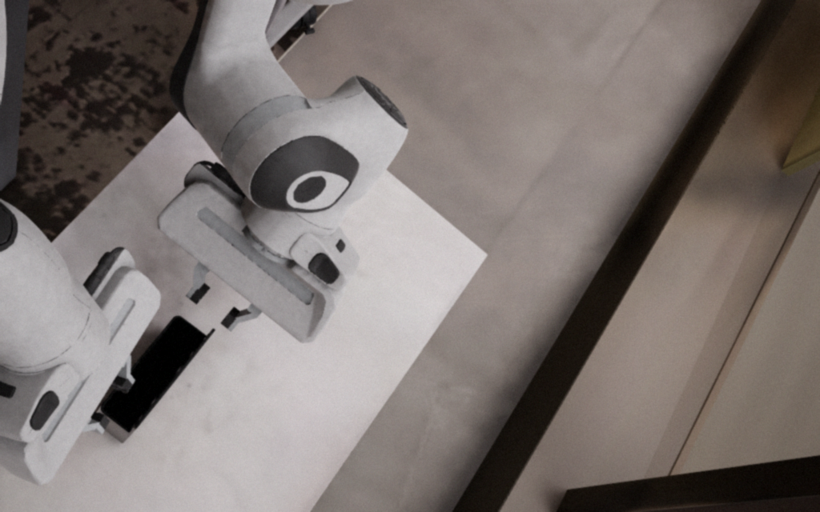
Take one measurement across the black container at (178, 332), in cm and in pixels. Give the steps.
Actual size ≈ 13.5 cm
Opposite edges: (106, 431), (192, 325)
Size in pixels = √((192 - 106)² + (431 - 325)²) = 136 px
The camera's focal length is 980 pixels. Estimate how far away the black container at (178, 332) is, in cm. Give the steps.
Distance = focal length · actual size / size in pixels = 980 · 13.5 / 136 = 97.3 cm
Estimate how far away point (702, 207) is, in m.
2.319
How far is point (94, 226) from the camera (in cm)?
106.7
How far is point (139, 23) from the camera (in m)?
1.981
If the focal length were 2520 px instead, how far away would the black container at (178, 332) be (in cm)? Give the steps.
Distance = focal length · actual size / size in pixels = 2520 · 13.5 / 136 = 250.1 cm
